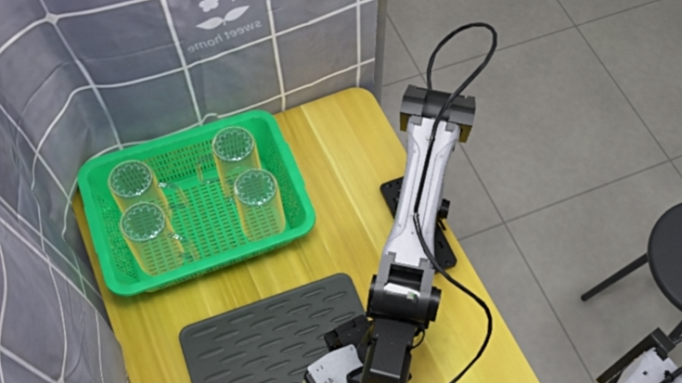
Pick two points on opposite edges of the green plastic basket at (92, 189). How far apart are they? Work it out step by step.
True size ≈ 35.1 cm
Edge pixels: (91, 234), (300, 171)
Size in pixels = √((300 − 91)² + (234 − 171)²) = 218 px
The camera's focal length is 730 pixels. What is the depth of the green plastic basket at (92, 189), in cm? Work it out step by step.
Depth = focal length × true size ÷ size in pixels = 730 × 35.1 ÷ 218 = 117.5 cm
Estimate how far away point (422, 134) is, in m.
0.886
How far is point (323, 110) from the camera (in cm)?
143.5
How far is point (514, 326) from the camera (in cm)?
203.4
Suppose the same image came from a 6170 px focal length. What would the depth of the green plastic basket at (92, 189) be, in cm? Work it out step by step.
Depth = focal length × true size ÷ size in pixels = 6170 × 35.1 ÷ 218 = 993.4 cm
